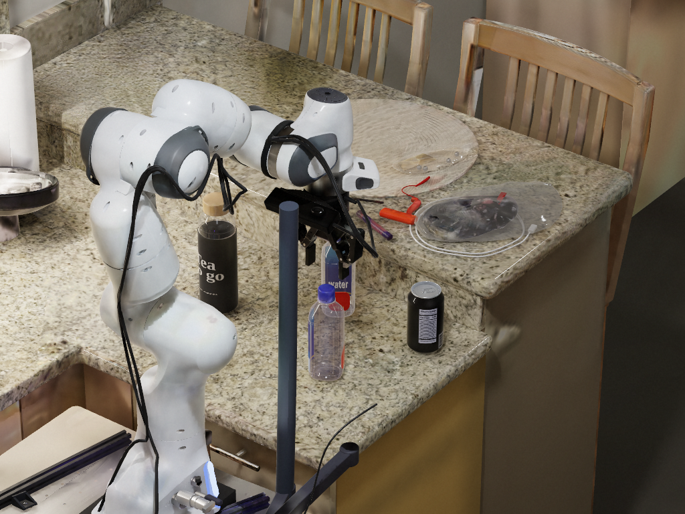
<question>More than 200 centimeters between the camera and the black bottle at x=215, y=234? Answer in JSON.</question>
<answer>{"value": true}</answer>
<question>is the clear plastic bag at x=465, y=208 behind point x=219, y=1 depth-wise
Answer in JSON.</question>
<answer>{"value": false}</answer>
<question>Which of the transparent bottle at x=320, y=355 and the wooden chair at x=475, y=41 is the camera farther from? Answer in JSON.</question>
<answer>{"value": "wooden chair"}</answer>
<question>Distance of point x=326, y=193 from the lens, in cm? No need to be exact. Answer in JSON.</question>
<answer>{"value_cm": 436}</answer>
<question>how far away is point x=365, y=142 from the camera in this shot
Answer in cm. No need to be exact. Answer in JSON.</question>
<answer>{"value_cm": 507}</answer>
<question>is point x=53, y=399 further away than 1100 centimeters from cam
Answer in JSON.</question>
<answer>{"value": false}</answer>
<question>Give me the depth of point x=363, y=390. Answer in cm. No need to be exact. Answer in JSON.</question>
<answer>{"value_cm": 457}</answer>
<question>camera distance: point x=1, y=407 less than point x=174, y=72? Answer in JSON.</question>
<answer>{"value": true}</answer>
